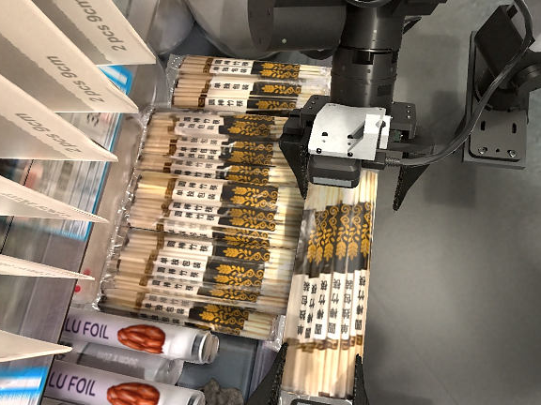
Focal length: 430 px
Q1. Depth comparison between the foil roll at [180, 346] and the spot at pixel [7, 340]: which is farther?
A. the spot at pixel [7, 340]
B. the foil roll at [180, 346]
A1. B

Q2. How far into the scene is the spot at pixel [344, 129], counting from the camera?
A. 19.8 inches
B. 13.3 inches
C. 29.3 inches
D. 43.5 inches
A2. B

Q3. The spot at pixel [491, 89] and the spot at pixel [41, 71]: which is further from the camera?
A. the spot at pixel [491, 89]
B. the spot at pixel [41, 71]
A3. A

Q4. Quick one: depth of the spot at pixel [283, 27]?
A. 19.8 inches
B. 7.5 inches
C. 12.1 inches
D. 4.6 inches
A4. C

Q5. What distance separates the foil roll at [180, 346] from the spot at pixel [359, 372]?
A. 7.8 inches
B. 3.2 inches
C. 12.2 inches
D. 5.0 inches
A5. A

